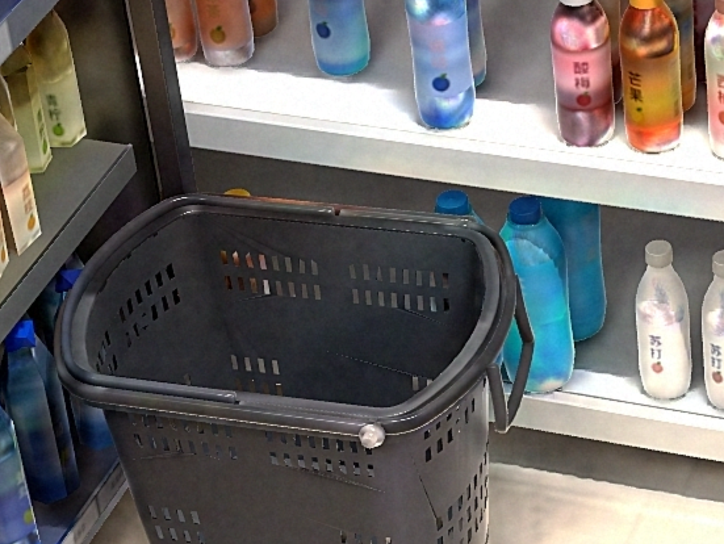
> Pixel (716, 419) is how far from the camera?
[a] 3.41 meters [b] 1.93 meters [c] 10.60 meters [d] 6.01 meters
a
> The plum juice bottle at pixel (577, 79) closer than 5.9 meters to the lens?
[a] No [b] Yes
b
> distance camera the empty black plastic basket at pixel (254, 498)
[a] 2.10 meters [b] 1.35 meters [c] 0.87 meters [d] 3.25 meters
d
> how far apart pixel (716, 419) and pixel (65, 322)
[a] 1.59 meters [b] 6.73 meters [c] 0.77 meters [d] 3.27 meters
c
> i need the depth for pixel (65, 322)
[a] 1.79 meters [b] 3.25 meters [c] 0.54 meters [d] 0.98 meters
b
> camera to pixel (586, 57) distance pls
[a] 6.49 meters [b] 3.18 meters
b
> Tell me the distance between the camera and pixel (438, 150).
[a] 2.34 meters [b] 3.30 meters
b
> How far apart are the plum juice bottle at pixel (577, 79) and the empty black plastic basket at pixel (254, 498) in real space, point to point?
[a] 0.33 meters [b] 0.19 meters [c] 0.59 meters [d] 0.11 meters
c
